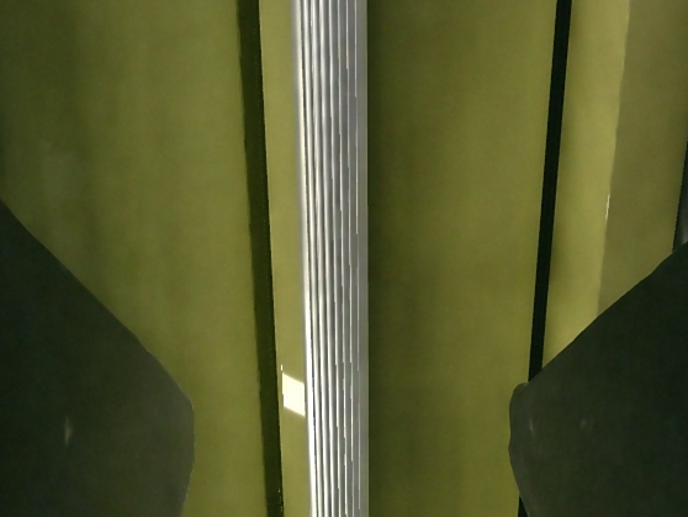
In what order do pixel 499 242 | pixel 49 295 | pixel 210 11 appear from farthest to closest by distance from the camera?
1. pixel 499 242
2. pixel 210 11
3. pixel 49 295

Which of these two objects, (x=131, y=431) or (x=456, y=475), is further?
(x=456, y=475)

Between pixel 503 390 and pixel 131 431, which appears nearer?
pixel 131 431

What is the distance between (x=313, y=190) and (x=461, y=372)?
60 millimetres

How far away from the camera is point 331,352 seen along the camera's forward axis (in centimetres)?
11.9

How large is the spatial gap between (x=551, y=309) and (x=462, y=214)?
0.102ft

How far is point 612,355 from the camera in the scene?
0.063 metres

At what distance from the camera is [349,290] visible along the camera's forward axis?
0.116 meters

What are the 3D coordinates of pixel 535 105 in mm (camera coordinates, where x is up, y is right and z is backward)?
(31, 39, -130)

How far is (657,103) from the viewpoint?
0.115 meters

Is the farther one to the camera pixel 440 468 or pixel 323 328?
pixel 440 468

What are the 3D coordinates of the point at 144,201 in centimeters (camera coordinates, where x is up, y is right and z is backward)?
(1.1, -3.8, -12.2)

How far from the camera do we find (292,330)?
0.413 feet

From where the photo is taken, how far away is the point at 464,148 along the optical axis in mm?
130

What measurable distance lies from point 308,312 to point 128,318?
38 millimetres

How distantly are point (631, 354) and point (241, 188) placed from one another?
0.083 m

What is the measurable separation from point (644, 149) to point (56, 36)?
0.107 meters

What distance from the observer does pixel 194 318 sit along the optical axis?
0.130m

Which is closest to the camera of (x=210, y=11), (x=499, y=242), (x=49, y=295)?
(x=49, y=295)

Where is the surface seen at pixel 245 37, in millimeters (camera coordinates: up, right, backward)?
(85, -38, -244)

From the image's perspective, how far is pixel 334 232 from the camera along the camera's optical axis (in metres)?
0.112

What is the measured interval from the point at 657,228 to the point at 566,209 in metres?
0.018

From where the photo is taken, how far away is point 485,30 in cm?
12.4
